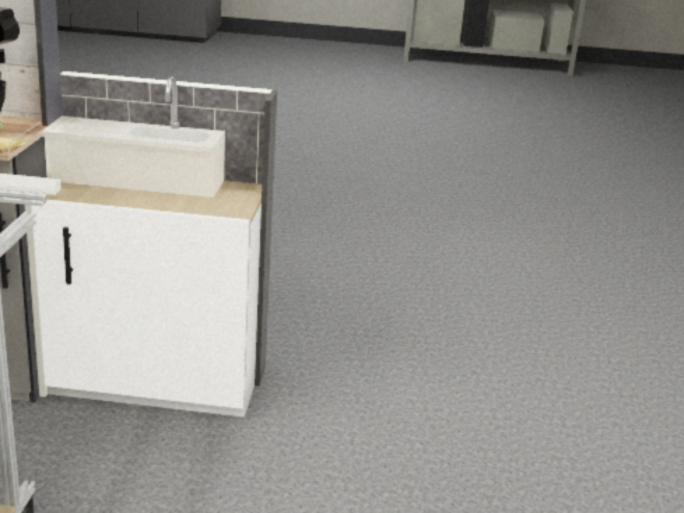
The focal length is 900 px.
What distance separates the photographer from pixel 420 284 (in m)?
2.730

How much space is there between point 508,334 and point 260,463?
2.910 feet

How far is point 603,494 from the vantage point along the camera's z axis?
189.0 centimetres

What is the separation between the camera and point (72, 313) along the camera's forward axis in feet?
6.414

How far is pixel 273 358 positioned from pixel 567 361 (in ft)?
2.516

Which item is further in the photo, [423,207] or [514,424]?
[423,207]

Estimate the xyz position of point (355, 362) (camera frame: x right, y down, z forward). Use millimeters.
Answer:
(35, 269, 2291)

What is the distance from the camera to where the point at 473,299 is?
2662 millimetres

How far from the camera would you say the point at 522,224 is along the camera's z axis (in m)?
3.234

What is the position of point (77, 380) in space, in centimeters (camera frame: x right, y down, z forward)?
(-59.7, 28.1, 202.6)

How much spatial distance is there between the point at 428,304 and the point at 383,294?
0.135m

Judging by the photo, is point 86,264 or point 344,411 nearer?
point 86,264

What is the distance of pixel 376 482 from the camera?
1866 mm

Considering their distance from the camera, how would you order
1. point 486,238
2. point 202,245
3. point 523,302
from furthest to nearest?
point 486,238 → point 523,302 → point 202,245

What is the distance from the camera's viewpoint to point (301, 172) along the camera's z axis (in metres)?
3.572

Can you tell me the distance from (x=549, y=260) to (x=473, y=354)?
0.715 m

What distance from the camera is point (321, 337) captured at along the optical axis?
2394 millimetres

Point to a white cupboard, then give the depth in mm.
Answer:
(181, 312), 1929 mm
